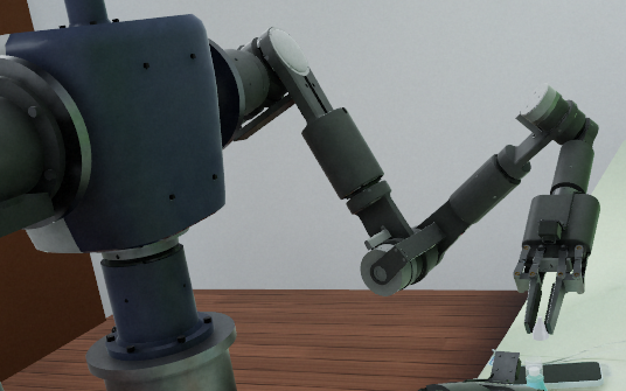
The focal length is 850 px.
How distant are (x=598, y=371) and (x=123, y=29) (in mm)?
864

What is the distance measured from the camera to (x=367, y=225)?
52.72 inches

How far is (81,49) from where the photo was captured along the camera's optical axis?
2.924 ft

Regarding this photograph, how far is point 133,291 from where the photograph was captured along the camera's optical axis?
1.043 metres

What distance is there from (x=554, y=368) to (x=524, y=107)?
0.437 metres

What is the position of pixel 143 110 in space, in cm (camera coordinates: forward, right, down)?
(94.7, -18.1, -9.1)

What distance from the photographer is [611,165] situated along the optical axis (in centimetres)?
269.5

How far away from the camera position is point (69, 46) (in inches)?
34.97

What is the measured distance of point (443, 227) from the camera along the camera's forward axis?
132.6 cm

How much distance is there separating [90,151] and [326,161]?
501 mm

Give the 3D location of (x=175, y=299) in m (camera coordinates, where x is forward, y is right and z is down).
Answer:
(1.060, -0.167, 0.128)

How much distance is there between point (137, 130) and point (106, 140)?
0.123 feet

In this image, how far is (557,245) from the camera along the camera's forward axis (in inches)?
40.83

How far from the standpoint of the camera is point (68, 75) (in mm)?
892

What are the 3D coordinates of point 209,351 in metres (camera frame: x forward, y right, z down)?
(1.045, -0.125, 0.191)

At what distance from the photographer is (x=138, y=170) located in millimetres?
943
